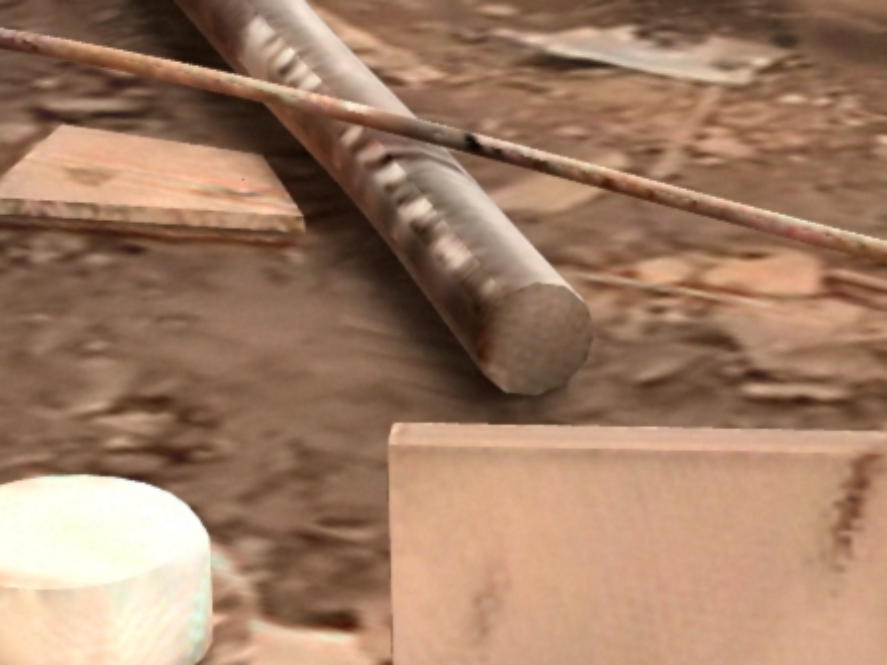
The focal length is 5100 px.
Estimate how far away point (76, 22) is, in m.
0.82
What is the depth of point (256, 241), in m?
0.73
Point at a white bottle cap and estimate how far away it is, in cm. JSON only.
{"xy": [50, 546], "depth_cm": 60.5}
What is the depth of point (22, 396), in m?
0.68
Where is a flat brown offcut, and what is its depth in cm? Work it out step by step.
Location: (209, 193)
Edges: (12, 168), (283, 185)
Span in the image = sqrt((283 - 12)^2 + (185 - 168)^2) = 272 px
Real span: about 4.1 cm
Depth = focal length * real span / span in the image = 5100 * 4.1 / 272 = 76.9 cm
